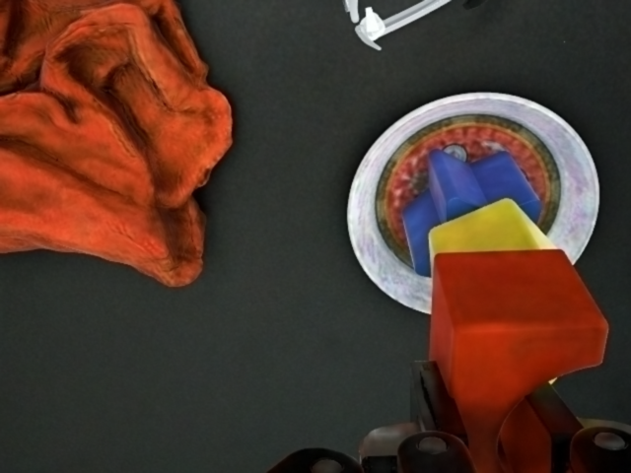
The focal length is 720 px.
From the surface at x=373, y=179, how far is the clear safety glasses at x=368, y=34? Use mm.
50
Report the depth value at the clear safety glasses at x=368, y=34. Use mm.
226
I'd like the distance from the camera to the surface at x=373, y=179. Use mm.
249
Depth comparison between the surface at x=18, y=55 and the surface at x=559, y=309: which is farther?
surface at x=18, y=55
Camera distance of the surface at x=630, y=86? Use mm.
242
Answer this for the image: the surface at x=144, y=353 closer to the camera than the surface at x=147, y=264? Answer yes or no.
No.
